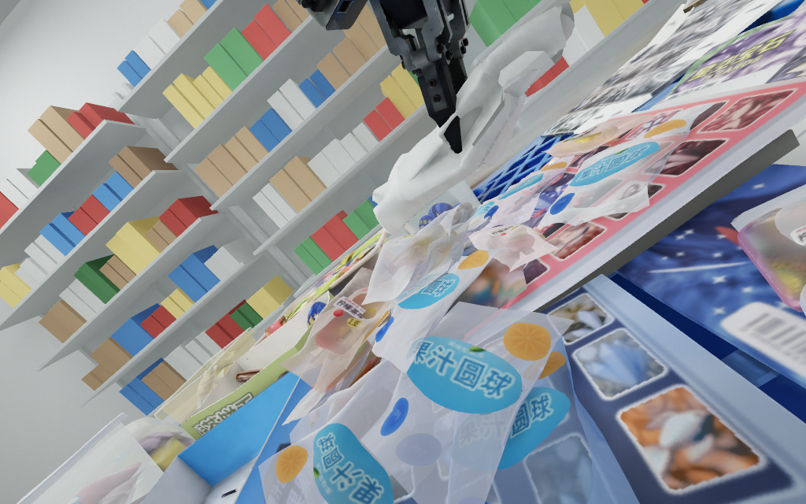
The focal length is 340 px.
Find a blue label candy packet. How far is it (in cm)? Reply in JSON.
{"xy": [467, 433], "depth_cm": 15.1}
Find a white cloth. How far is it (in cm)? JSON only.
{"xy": [423, 165], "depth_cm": 26.6}
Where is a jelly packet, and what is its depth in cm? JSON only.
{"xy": [509, 235], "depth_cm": 26.1}
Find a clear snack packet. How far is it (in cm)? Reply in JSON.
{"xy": [644, 156], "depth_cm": 22.2}
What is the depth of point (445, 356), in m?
0.18
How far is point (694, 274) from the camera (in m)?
0.18
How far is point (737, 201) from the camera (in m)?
0.19
